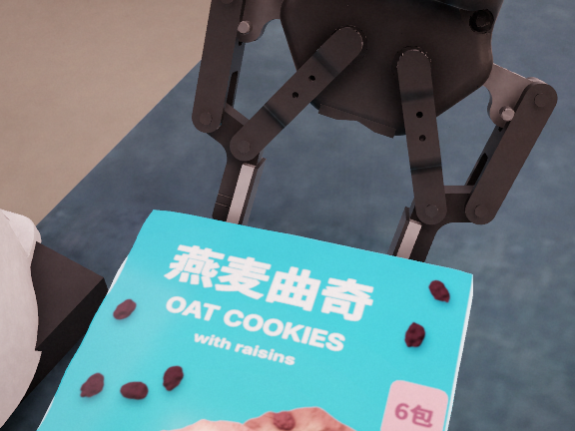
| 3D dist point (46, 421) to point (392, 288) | 13.2 cm |
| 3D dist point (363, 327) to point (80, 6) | 174.5 cm |
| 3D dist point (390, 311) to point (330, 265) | 3.0 cm |
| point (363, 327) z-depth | 28.7 cm |
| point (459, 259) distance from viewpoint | 41.8 cm |
